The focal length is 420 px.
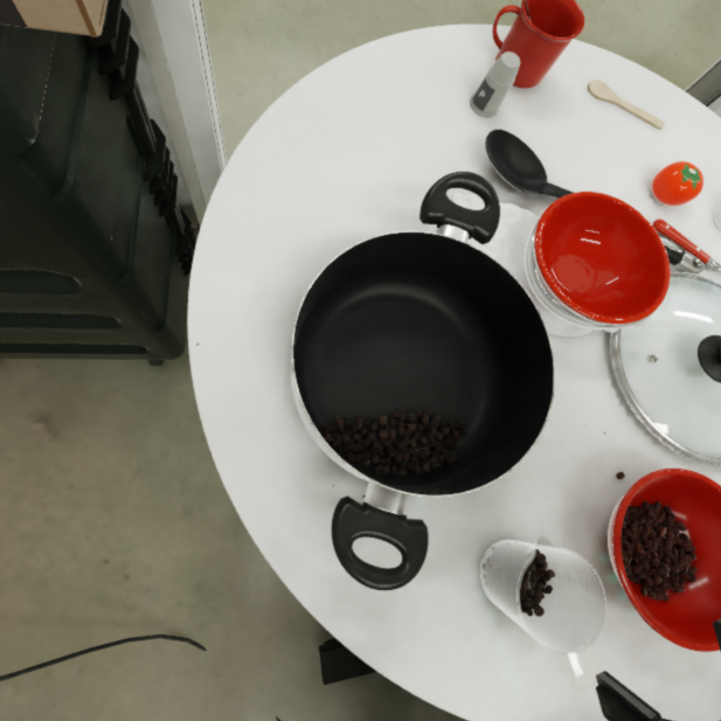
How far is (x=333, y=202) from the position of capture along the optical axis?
517 mm

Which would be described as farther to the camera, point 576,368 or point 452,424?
point 576,368

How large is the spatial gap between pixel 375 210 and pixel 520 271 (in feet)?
0.646

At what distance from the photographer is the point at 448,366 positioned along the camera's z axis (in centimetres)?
49.5

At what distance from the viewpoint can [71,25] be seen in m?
0.270

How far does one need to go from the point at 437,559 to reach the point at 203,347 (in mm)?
329

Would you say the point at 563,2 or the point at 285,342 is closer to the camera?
the point at 285,342

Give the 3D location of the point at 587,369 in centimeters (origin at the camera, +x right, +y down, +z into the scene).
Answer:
(27.3, 1.0, 53.3)

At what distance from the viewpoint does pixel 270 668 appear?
3.298 feet

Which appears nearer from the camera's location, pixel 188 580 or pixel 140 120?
pixel 140 120

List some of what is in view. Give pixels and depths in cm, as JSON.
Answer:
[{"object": "pot", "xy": [425, 344], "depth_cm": 49.6}, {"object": "measuring cup", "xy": [572, 583], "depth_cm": 41.7}, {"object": "clear bowl", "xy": [574, 319], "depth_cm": 48.4}, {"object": "empty red bowl", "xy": [605, 250], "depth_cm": 54.6}]

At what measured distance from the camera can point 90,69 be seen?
457mm

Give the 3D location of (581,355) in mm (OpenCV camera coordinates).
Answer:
(268, -7, 536)

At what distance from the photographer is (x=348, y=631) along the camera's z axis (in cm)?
41.6

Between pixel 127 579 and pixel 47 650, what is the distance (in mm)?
206

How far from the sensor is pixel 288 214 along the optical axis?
0.502 metres

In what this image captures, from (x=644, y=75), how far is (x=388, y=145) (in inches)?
17.86

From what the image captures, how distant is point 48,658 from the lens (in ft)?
3.017
